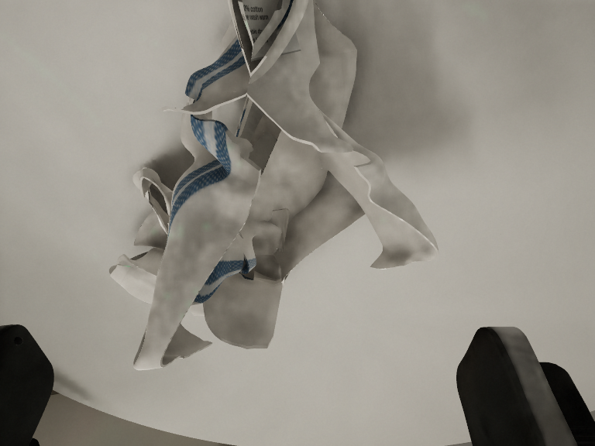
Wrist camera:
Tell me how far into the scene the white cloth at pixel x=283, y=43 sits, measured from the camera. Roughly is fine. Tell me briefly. Somewhere near 17 cm.
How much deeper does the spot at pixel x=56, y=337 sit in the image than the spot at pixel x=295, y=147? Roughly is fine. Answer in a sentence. That's about 24 cm.
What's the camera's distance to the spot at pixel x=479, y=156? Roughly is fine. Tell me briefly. Roughly 32 cm from the viewpoint.
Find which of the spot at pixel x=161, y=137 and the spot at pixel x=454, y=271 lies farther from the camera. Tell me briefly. Looks like the spot at pixel x=454, y=271.
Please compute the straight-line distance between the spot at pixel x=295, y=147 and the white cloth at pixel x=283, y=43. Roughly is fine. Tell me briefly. ~11 cm
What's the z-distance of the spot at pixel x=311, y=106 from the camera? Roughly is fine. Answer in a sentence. I'd estimate 19 cm.
